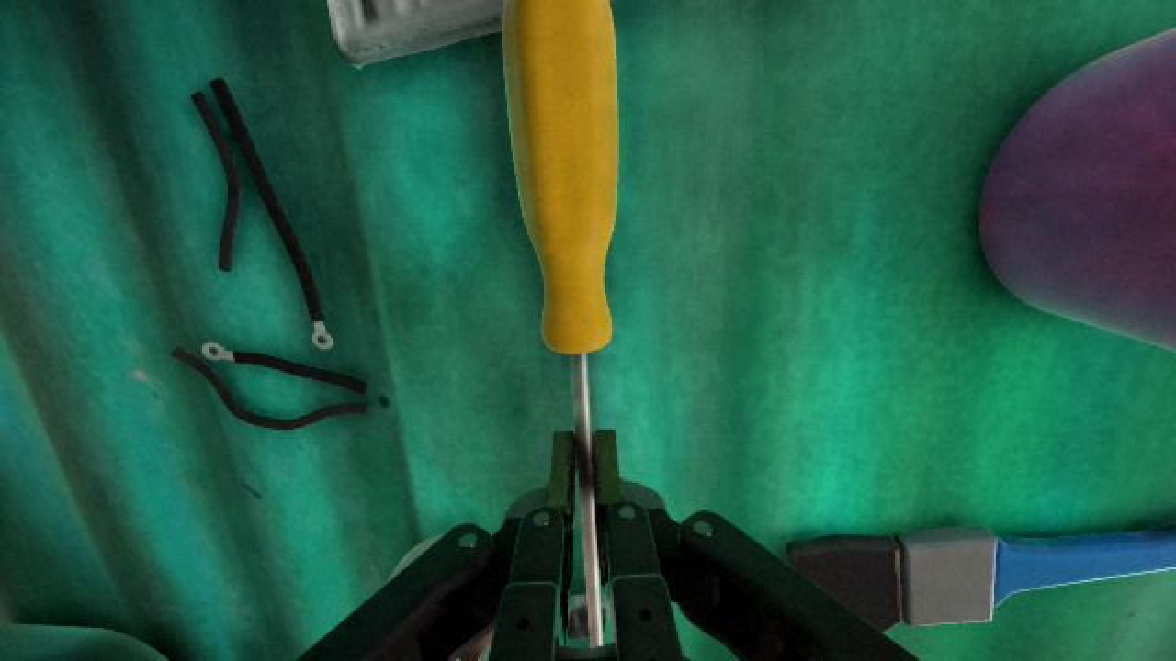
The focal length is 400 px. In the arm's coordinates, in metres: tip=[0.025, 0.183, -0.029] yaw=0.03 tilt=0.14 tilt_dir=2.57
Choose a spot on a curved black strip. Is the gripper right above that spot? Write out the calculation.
Curved black strip: pixel (226, 399)
Going straight down, the gripper lands at: (594, 413)
Gap right in the picture ≈ -0.182 m
Gap up in the picture ≈ 0.009 m
Picture right, in the arm's axes = (cos(yaw), sin(yaw)) = (cos(0.03), sin(0.03)) = (1.000, 0.030)
Picture up, in the arm's axes = (-sin(yaw), cos(yaw)) = (-0.030, 1.000)
Move = gap right · picture right + gap up · picture up = -0.182 · (1.000, 0.030) + 0.009 · (-0.030, 1.000) = (-0.182, 0.004) m
Goal = tip + move = (0.025, 0.183) + (-0.182, 0.004) = (-0.157, 0.187) m
Distance to move = √((-0.182)² + 0.004²) = 0.182 m
Lined up (within 0.02 m)? 0.182 ≥ 0.02, so no
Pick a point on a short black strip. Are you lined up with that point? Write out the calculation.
Short black strip: pixel (217, 138)
Going straight down, the gripper lands at: (594, 413)
Gap right in the picture ≈ -0.148 m
Gap up in the picture ≈ 0.126 m
Picture right, in the arm's axes = (cos(yaw), sin(yaw)) = (cos(0.03), sin(0.03)) = (1.000, 0.030)
Picture up, in the arm's axes = (-sin(yaw), cos(yaw)) = (-0.030, 1.000)
Move = gap right · picture right + gap up · picture up = -0.148 · (1.000, 0.030) + 0.126 · (-0.030, 1.000) = (-0.152, 0.122) m
Goal = tip + move = (0.025, 0.183) + (-0.152, 0.122) = (-0.127, 0.305) m
Distance to move = √((-0.152)² + 0.122²) = 0.195 m
Lined up (within 0.02 m)? 0.195 ≥ 0.02, so no
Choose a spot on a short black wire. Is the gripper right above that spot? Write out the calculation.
Short black wire: pixel (274, 364)
Going straight down, the gripper lands at: (594, 413)
Gap right in the picture ≈ -0.150 m
Gap up in the picture ≈ 0.028 m
Picture right, in the arm's axes = (cos(yaw), sin(yaw)) = (cos(0.03), sin(0.03)) = (1.000, 0.030)
Picture up, in the arm's axes = (-sin(yaw), cos(yaw)) = (-0.030, 1.000)
Move = gap right · picture right + gap up · picture up = -0.150 · (1.000, 0.030) + 0.028 · (-0.030, 1.000) = (-0.151, 0.024) m
Goal = tip + move = (0.025, 0.183) + (-0.151, 0.024) = (-0.126, 0.207) m
Distance to move = √((-0.151)² + 0.024²) = 0.153 m
Lined up (within 0.02 m)? 0.153 ≥ 0.02, so no
